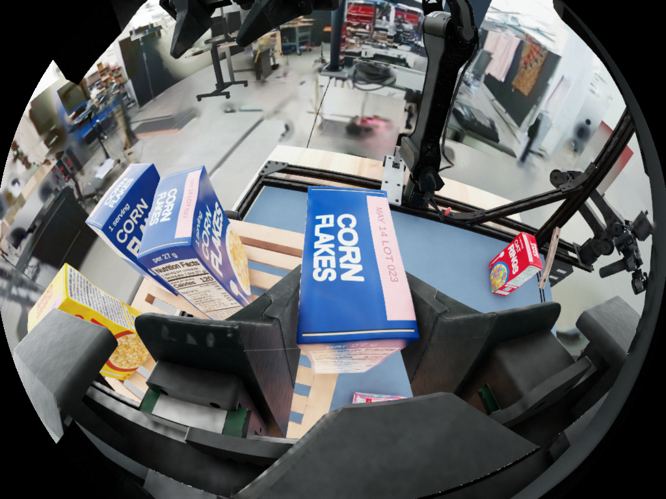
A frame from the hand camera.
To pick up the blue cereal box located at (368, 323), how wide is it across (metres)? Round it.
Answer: 0.04
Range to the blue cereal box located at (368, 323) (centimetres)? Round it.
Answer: 7
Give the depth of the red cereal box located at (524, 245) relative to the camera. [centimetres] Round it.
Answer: 32
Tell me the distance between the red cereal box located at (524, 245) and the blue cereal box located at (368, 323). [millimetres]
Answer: 424
